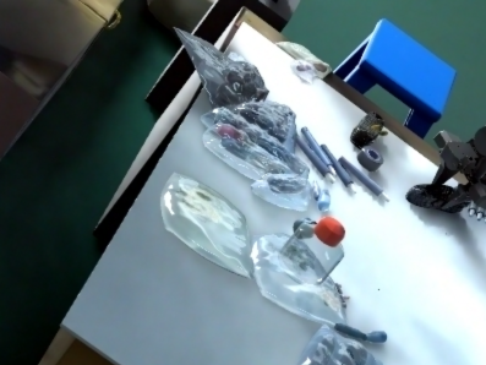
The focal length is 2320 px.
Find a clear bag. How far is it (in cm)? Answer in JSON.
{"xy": [305, 303], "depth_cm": 393.0}
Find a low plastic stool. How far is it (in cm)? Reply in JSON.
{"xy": [396, 59], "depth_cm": 522.3}
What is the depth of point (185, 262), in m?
3.825
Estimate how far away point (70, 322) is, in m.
3.516
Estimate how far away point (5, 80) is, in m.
4.235
